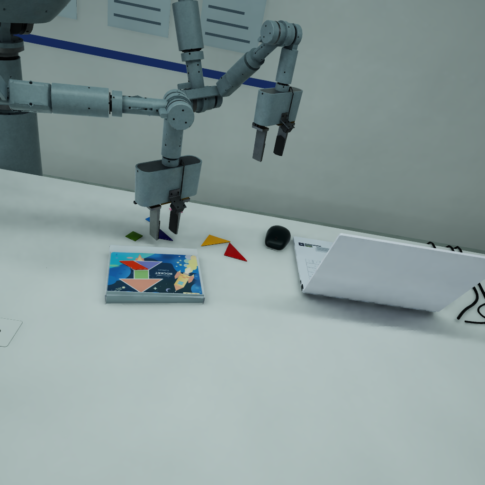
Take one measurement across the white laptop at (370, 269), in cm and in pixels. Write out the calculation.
Real size ≈ 39.0 cm
Endpoints: (296, 259), (475, 285)
Size in the image = sqrt((475 - 296)^2 + (285 - 259)^2) = 181 px
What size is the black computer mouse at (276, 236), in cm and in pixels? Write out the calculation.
Real size ≈ 6.4 cm
Endpoints: (266, 233), (289, 241)
Size in the image = sqrt((289 - 266)^2 + (241 - 233)^2) = 24 px
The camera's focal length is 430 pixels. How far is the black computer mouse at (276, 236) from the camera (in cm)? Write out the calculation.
Distance = focal length * real size / size in the image = 430 * 6.4 / 24 = 114.7 cm
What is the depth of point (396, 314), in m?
0.98
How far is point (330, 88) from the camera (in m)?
2.28
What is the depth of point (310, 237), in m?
1.19
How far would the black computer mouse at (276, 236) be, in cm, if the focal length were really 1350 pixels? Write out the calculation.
Distance = focal length * real size / size in the image = 1350 * 6.4 / 24 = 360.0 cm
